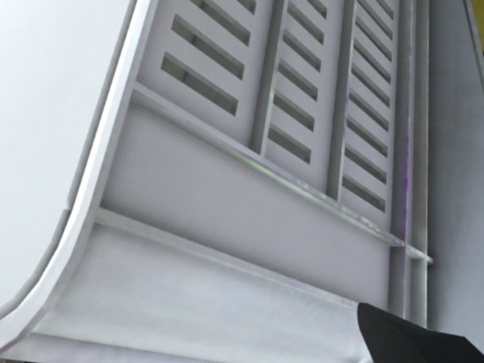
### I need the distance from the fingertips to the empty white crate at (268, 279). Answer in cm. A rough figure will do.
Approx. 9 centimeters.

### I need the distance from the fingertips to pixel (416, 223). Answer in cm. A rough figure will do.
Approx. 26 centimeters.

### I need the distance from the fingertips to pixel (13, 131). Answer in cm. A rough figure will do.
Approx. 14 centimeters.

